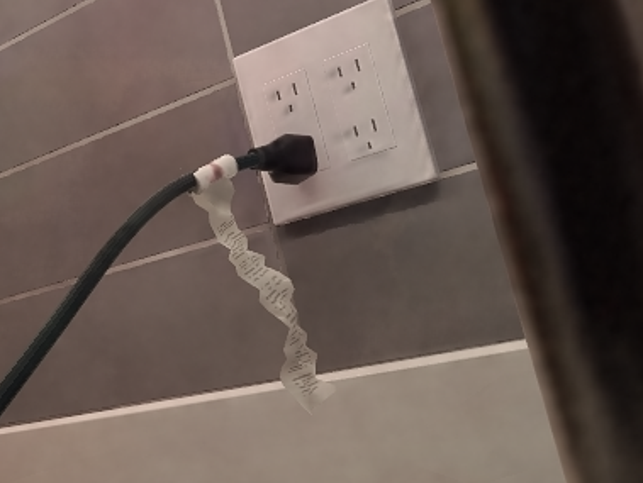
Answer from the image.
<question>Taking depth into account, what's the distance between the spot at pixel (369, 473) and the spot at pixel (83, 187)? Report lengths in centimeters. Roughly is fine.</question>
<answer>about 31 centimeters</answer>
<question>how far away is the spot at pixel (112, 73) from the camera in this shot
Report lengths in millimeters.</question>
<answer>about 683 millimeters</answer>
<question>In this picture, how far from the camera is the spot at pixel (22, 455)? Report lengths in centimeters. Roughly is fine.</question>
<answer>about 74 centimeters</answer>
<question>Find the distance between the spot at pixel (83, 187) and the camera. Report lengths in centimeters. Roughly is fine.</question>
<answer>about 71 centimeters</answer>
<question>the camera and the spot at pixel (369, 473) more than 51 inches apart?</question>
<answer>no</answer>
